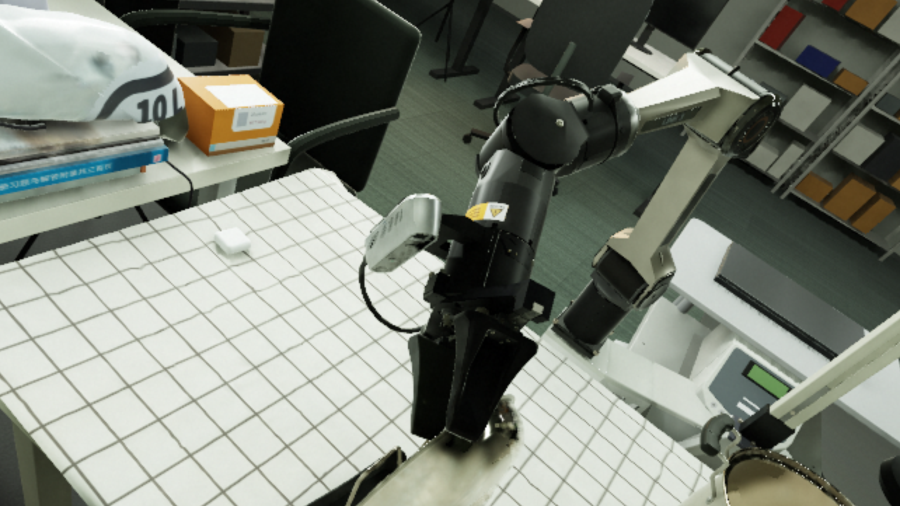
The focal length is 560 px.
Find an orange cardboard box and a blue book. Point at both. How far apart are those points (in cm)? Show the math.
Orange cardboard box: at (247, 107), depth ≈ 84.7 cm
Blue book: at (82, 168), depth ≈ 66.1 cm
Gap across the image ≈ 20.7 cm
Depth gap = 84.7 - 66.1 = 18.6 cm
Distance = sqrt(gap across the image^2 + depth gap^2) = sqrt(20.7^2 + 18.6^2) = 27.8 cm
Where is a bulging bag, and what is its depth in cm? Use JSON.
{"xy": [58, 65], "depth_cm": 60.2}
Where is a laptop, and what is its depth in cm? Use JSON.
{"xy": [775, 297], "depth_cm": 111.9}
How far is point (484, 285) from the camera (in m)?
0.364
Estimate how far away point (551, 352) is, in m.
0.842
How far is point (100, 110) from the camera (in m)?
0.666
